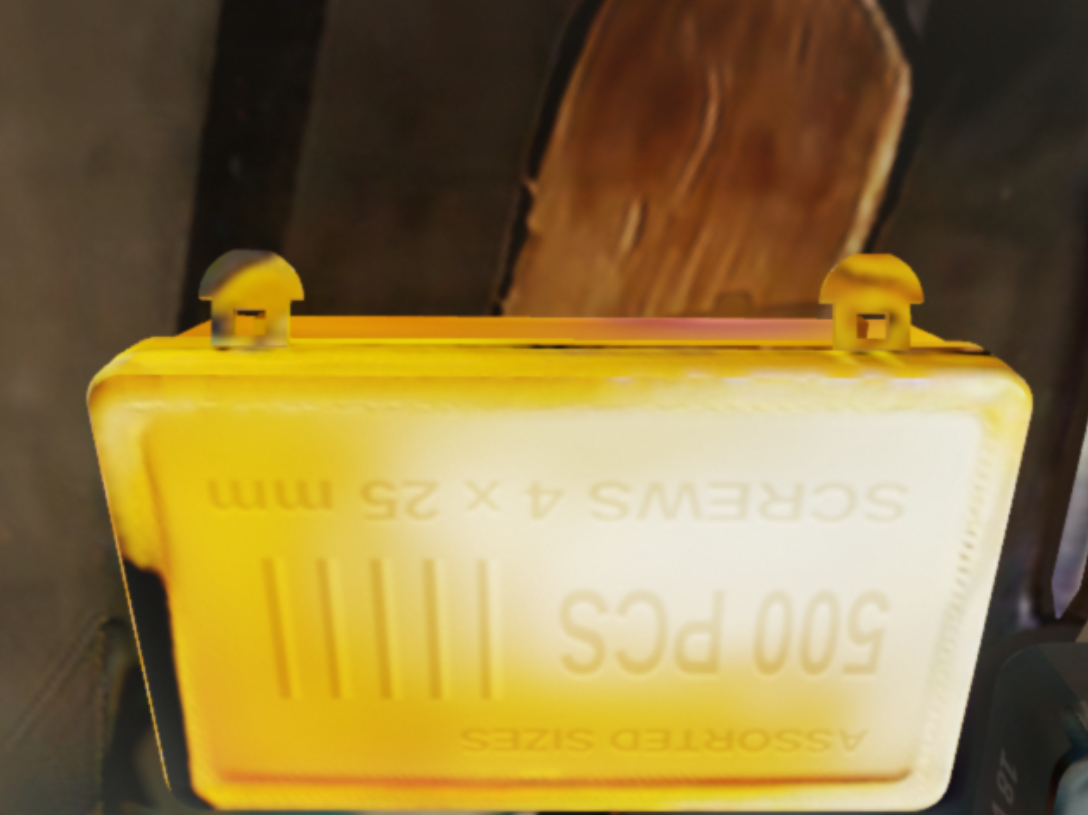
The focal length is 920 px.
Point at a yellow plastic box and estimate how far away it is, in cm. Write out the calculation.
Pixel: (351, 560)
Opposite edges: (114, 529), (1004, 534)
Span in the image = √((1004 - 114)² + (534 - 529)²) = 890 px
Actual span ≈ 17.3 cm
Distance = focal length × actual span / span in the image = 920 × 17.3 / 890 = 17.9 cm
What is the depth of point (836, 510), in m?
0.178
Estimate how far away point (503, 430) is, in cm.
17.1
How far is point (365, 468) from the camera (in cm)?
17.4
